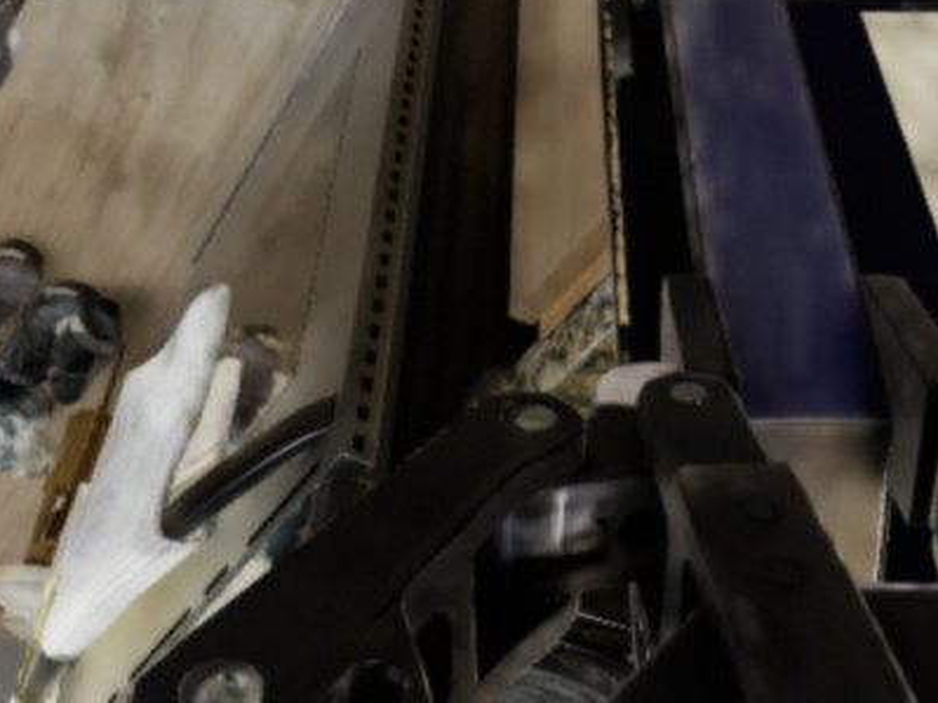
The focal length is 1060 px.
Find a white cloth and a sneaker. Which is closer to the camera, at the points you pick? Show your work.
White cloth: at (163, 417), depth ≈ 72.6 cm
Sneaker: at (57, 337), depth ≈ 174.6 cm
Depths: 72.6 < 174.6
Closer: white cloth
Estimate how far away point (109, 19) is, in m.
1.384
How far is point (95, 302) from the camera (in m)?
1.714
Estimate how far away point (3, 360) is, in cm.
180.7
